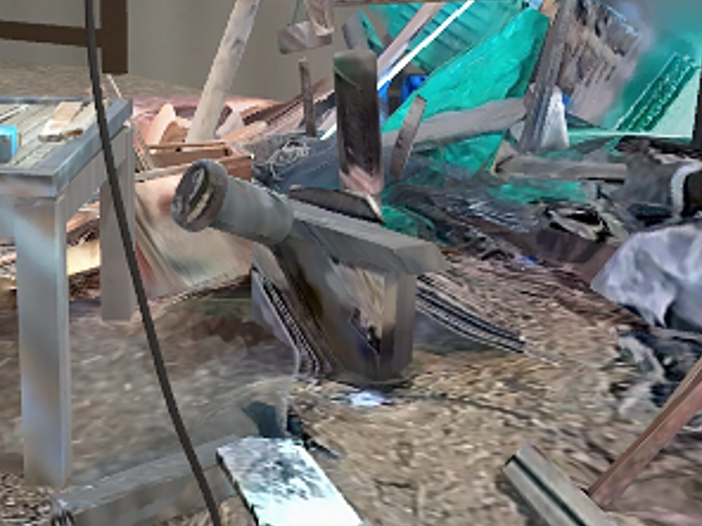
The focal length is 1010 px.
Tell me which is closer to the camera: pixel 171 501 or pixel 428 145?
pixel 171 501

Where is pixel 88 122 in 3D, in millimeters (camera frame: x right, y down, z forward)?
(-311, -168, 1200)

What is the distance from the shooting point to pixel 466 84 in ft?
5.928

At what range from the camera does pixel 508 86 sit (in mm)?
1754

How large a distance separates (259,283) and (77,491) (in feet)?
1.439

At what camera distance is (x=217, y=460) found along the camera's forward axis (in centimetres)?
108.4

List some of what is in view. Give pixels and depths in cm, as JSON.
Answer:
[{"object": "grey block", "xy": [157, 496], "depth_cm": 104.6}, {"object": "bright blue block", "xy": [5, 138], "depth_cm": 105.1}]

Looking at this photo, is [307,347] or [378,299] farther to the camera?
[307,347]

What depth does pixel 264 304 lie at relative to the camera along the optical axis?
1.396 meters

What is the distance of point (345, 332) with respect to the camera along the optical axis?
1302 mm

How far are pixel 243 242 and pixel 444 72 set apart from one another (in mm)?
575

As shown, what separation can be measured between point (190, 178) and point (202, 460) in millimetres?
336

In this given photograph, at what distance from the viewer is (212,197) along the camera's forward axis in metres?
1.178

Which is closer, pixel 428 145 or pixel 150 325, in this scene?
pixel 150 325

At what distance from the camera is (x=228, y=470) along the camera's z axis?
1057mm

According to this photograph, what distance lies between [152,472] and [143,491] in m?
0.036

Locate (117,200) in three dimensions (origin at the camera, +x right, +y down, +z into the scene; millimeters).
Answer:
(-159, -43, 691)

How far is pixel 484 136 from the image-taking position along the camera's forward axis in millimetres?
1723
